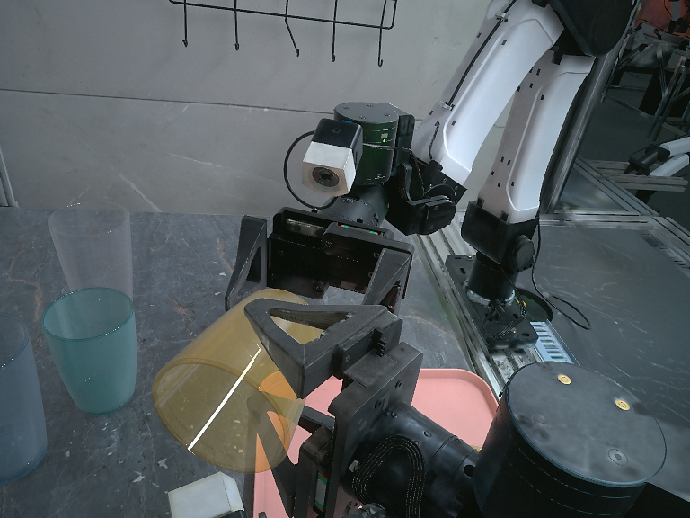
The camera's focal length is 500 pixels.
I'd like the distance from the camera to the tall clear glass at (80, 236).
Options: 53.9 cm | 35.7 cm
53.9 cm
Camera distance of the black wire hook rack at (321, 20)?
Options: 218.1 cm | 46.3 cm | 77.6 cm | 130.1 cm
77.6 cm
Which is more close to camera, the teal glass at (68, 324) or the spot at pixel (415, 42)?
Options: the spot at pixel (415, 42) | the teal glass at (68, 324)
the teal glass at (68, 324)
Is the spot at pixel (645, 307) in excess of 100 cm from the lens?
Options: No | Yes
No
